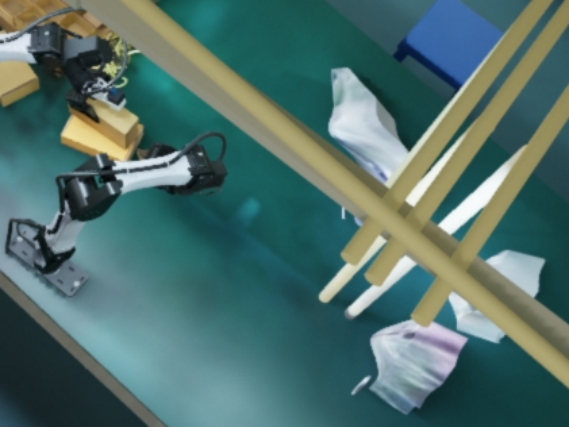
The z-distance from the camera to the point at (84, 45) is 6.2 feet.
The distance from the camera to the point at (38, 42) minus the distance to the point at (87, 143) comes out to -0.9 feet.
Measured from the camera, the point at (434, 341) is 6.7 feet away.
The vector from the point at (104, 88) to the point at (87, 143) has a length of 0.8 feet.
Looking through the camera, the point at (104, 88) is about 6.4 feet away.
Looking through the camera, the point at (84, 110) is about 6.6 feet away.
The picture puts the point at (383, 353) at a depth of 6.7 feet.
